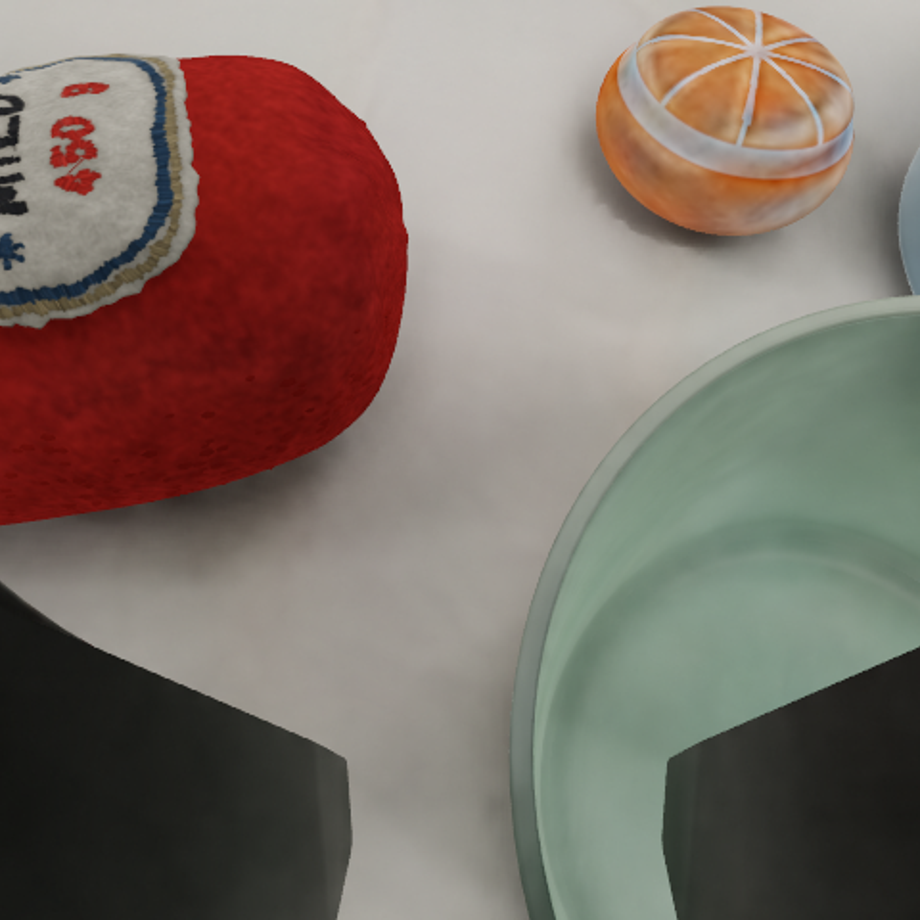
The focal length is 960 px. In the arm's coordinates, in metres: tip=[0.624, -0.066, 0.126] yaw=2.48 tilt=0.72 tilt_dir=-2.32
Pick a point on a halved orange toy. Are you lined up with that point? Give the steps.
Halved orange toy: at (746, 165)
Spot straight below the gripper: (469, 810)
Error right in the picture ≈ 0.054 m
Error up in the picture ≈ 0.127 m
Picture right, in the arm's axes = (cos(yaw), sin(yaw)) = (cos(2.48), sin(2.48)) = (-0.789, 0.614)
Picture up, in the arm's axes = (-sin(yaw), cos(yaw)) = (-0.614, -0.789)
Move = error right · picture right + error up · picture up = 0.054 · (-0.789, 0.614) + 0.127 · (-0.614, -0.789) = (-0.121, -0.067) m
New position = tip + move = (0.624, -0.066) + (-0.121, -0.067) = (0.503, -0.133) m
Distance to move = √((-0.121)² + (-0.067)²) = 0.138 m
Lined up (within 0.02 m)? 0.138 ≥ 0.02, so no
